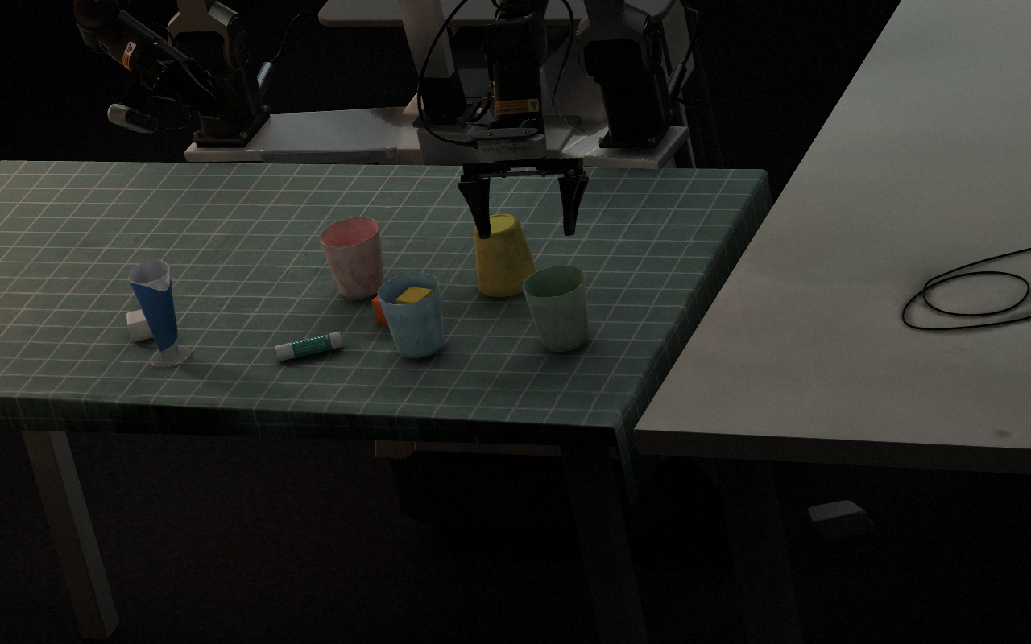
What is the length of the pink cup at (363, 268) at its widest or tallest, whichever is longer in meters? Digits only.
0.10
What is the length of the green cup at (561, 319) at its widest or tallest, whichever is longer in meters? Digits only.
0.10
Let's figure out how wide the pink cup at (363, 268) is. (in meters) Digits only.
0.07
